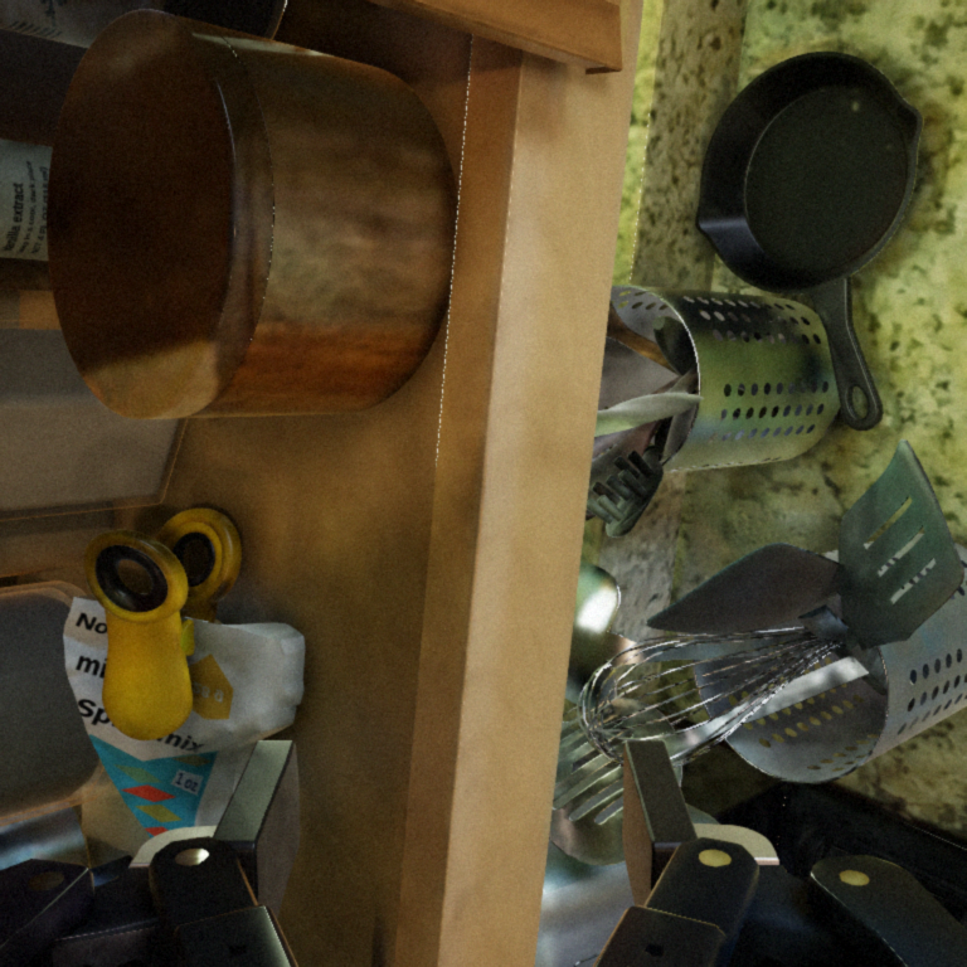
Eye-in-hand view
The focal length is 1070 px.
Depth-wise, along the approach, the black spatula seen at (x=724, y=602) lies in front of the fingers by 11.9 in.
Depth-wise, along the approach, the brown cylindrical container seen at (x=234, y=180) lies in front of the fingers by 1.7 in.
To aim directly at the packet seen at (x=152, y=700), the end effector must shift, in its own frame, down.
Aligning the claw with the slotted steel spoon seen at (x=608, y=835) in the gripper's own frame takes 2.9 in right and 8.5 in down.
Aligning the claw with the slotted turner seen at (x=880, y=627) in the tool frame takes 7.6 in right and 2.8 in down.
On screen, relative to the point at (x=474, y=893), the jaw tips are higher.
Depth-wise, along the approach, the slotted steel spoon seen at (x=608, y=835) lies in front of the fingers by 14.3 in.
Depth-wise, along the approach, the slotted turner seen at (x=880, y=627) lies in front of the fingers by 11.7 in.
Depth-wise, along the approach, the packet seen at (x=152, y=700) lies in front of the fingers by 5.2 in.
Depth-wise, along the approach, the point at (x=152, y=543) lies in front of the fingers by 4.8 in.
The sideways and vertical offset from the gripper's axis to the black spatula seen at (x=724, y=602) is 4.7 in right and 2.4 in down.
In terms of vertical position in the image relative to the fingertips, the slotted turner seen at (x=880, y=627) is further up.
